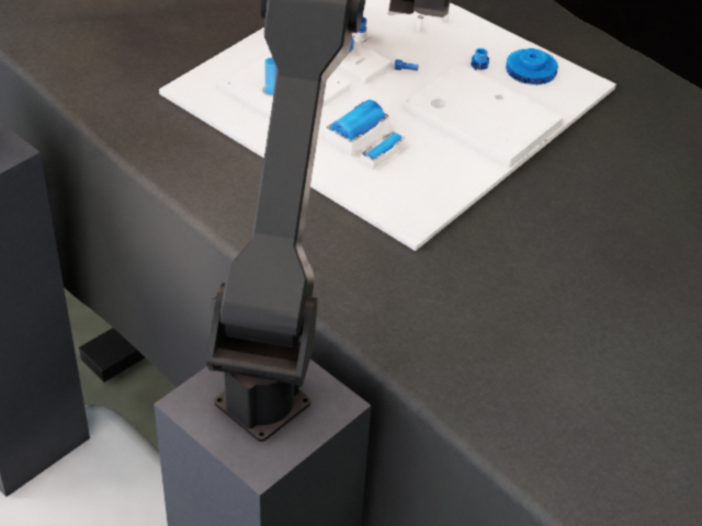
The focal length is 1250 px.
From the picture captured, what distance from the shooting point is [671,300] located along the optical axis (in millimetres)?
1250

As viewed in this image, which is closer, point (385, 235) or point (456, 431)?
point (456, 431)

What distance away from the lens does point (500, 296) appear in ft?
4.08

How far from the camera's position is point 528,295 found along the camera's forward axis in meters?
1.25

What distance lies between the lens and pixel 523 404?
1.15 m

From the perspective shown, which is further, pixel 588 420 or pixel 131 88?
pixel 131 88

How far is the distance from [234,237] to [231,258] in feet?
0.09

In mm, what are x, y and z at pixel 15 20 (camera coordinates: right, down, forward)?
(-417, -302, 1551)

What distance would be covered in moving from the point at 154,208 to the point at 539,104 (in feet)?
1.50

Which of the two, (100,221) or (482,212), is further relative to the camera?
(100,221)

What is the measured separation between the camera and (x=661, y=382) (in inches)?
46.16

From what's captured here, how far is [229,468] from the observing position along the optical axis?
3.562ft

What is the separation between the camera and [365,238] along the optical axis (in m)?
1.30

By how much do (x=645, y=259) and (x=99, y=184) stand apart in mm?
617

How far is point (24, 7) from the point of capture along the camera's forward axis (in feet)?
5.16

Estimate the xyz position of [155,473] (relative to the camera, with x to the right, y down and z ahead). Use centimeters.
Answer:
(-26.7, 28.8, 170.3)

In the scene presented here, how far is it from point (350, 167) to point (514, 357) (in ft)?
1.01
